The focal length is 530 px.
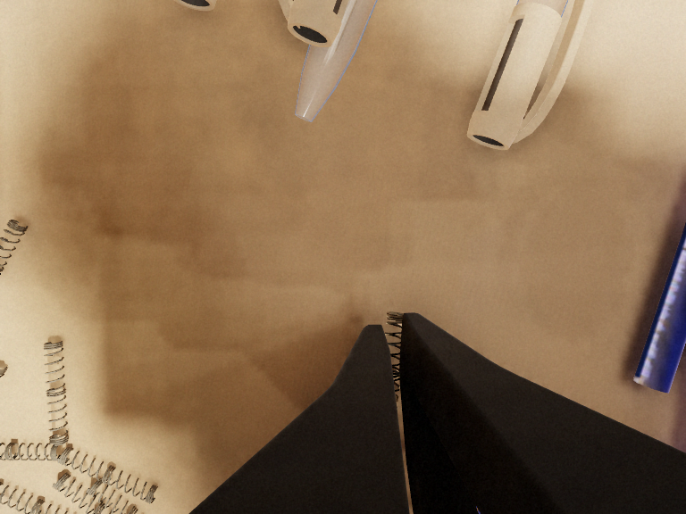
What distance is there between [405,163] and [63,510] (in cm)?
11.4

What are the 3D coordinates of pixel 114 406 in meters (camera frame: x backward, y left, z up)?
(-0.123, 0.053, -0.035)

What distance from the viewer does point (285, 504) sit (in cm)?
3.8

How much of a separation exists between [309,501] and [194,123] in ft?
0.325

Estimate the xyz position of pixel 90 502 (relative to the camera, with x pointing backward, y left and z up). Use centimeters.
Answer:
(-12.2, 5.8, -5.7)

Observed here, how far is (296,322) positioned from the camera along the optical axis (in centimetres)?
12.0

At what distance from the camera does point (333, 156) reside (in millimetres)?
118

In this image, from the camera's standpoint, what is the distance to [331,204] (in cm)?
11.8

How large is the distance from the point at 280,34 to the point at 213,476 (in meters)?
0.102

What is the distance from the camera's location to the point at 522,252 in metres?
0.117

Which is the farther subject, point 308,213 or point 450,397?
point 308,213

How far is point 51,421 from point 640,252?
138mm

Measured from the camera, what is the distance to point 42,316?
4.84 inches

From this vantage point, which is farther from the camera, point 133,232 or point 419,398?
point 133,232

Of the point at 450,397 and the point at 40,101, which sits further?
the point at 40,101

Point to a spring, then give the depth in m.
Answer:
[54,455], 0.121 m

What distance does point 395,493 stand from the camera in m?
0.039

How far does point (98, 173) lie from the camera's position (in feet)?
0.396
